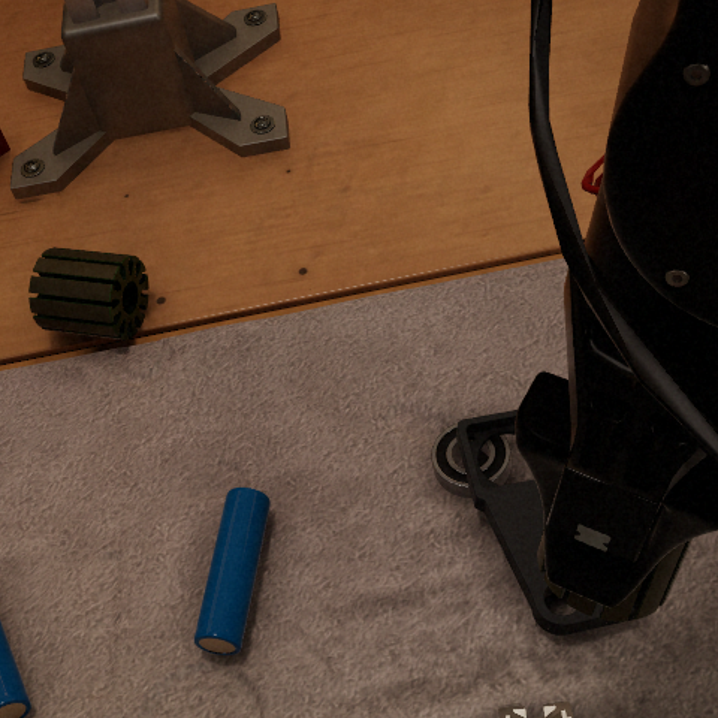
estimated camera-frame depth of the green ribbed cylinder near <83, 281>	21.8 inches
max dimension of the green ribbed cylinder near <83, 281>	2.2 inches
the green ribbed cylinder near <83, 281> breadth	1.5 inches
